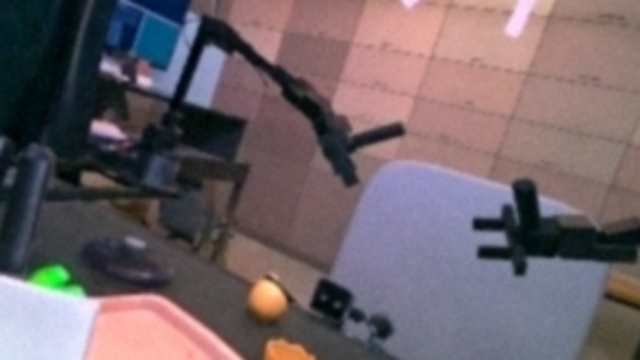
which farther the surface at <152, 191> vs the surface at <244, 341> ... surface at <152, 191>
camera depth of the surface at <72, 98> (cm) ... 93.1
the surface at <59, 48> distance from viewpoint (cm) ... 77.4
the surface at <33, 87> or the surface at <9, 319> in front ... surface at <9, 319>
